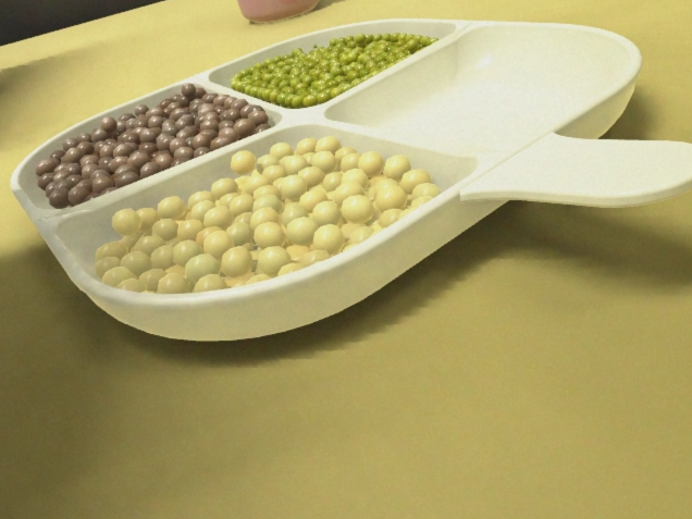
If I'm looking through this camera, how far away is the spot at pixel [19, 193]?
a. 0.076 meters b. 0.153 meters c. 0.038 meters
b.
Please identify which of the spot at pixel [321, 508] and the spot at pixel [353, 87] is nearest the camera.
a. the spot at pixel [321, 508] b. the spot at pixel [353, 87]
a.
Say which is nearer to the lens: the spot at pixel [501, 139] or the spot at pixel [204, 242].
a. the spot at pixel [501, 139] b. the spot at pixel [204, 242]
b.
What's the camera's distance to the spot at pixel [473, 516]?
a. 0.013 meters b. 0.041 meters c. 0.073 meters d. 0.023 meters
c.
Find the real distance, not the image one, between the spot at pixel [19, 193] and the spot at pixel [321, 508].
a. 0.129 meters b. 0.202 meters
a.
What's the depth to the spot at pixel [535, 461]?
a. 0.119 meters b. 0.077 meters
b.
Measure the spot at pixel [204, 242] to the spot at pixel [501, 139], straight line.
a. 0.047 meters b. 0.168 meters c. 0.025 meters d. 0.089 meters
d.
